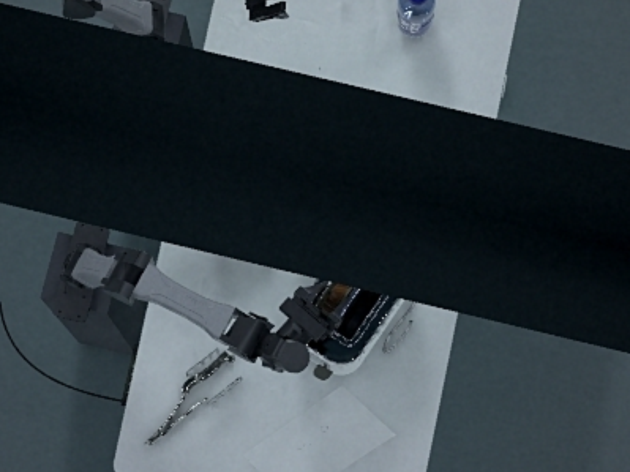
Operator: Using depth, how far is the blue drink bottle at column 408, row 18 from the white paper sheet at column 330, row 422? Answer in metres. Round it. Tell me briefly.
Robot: ~0.8 meters
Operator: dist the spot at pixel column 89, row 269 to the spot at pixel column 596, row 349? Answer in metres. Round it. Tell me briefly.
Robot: I'd say 1.4 meters.
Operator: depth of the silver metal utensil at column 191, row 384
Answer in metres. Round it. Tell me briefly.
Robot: Its depth is about 4.3 meters.
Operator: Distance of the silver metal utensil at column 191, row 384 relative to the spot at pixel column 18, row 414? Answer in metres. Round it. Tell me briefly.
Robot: I get 0.9 meters.
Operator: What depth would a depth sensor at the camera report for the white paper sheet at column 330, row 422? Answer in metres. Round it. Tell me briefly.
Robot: I'd say 4.3 meters.
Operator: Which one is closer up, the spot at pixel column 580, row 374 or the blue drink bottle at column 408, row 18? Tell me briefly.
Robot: Should be the blue drink bottle at column 408, row 18.
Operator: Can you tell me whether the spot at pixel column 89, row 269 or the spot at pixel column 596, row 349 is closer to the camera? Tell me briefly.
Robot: Closer: the spot at pixel column 89, row 269
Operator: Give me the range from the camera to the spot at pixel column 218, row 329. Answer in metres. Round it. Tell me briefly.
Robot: That's 4.0 meters.
